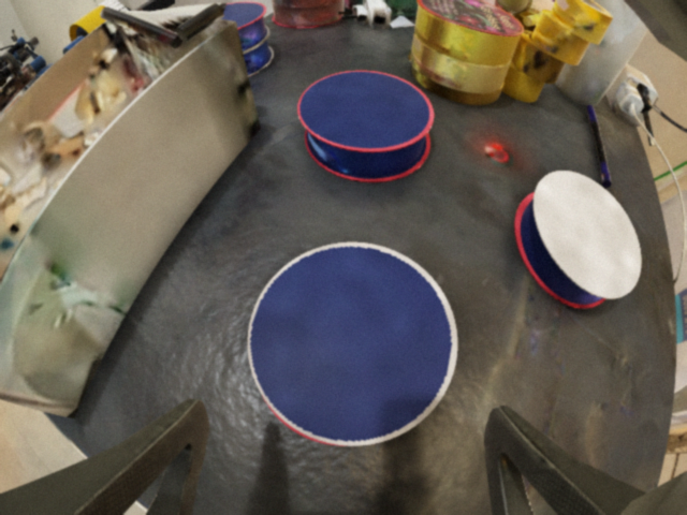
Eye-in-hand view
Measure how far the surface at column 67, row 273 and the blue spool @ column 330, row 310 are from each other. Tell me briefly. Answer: About 0.135 m.
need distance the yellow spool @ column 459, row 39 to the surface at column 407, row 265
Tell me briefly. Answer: Approximately 0.191 m.
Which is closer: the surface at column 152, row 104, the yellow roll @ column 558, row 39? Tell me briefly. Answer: Looks like the surface at column 152, row 104.
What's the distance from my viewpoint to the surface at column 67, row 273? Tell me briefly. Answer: Roughly 0.120 m from the viewpoint.
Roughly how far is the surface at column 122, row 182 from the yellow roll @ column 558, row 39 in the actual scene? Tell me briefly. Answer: 0.340 m
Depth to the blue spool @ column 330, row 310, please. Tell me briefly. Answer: About 0.148 m from the camera.
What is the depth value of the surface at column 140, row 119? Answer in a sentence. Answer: The camera is 0.132 m from the surface at column 140, row 119.
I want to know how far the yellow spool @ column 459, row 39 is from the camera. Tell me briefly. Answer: Depth: 0.204 m.
